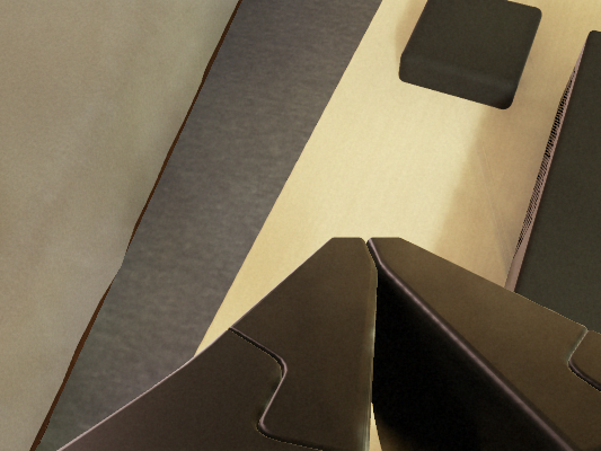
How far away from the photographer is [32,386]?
1.046m

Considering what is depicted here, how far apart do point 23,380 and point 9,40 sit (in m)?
0.582

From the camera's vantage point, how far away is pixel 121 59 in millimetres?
1173

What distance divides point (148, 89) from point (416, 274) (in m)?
1.247

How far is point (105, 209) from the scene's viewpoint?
1.170 meters

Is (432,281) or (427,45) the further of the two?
(427,45)

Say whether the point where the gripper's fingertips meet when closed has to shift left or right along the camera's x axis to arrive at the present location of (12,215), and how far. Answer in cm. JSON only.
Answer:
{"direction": "left", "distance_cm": 42.3}

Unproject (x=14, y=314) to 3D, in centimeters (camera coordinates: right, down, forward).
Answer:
(-39.6, 12.2, 94.8)

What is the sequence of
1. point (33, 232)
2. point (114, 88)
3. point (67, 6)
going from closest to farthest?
point (33, 232)
point (114, 88)
point (67, 6)

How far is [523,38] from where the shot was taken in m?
0.641

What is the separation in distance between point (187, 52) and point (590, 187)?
106.3 centimetres

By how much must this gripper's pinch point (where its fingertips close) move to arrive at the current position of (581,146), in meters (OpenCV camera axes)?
(0.198, -0.065, 0.421)

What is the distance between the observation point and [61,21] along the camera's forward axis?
1.207m

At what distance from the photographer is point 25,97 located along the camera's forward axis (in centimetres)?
112.2

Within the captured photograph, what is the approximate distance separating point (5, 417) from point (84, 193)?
353 mm

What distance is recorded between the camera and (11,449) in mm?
1027

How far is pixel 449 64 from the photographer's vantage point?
0.627 meters

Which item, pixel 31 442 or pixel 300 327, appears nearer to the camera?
pixel 300 327

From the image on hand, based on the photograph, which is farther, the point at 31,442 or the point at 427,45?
the point at 31,442

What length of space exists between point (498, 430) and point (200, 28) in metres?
1.482

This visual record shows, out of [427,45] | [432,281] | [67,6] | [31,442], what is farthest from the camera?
[67,6]

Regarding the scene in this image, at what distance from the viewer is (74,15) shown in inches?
47.85

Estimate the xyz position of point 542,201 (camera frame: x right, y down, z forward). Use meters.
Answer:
(0.169, -0.017, 0.482)

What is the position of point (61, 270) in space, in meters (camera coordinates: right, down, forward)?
(-0.367, 0.068, 1.055)

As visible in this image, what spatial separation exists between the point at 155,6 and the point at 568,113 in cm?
91.9

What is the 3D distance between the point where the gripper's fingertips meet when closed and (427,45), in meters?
0.592

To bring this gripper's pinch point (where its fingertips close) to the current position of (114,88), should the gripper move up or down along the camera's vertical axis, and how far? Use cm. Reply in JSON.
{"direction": "up", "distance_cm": 23.7}
